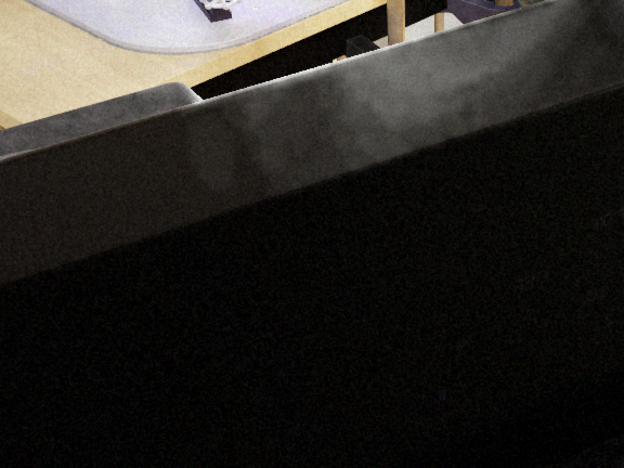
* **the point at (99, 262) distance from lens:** 334 mm.
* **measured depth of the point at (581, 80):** 394 mm.
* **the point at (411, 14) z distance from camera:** 1451 mm.
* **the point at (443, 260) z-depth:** 387 mm.
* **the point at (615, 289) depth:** 426 mm.
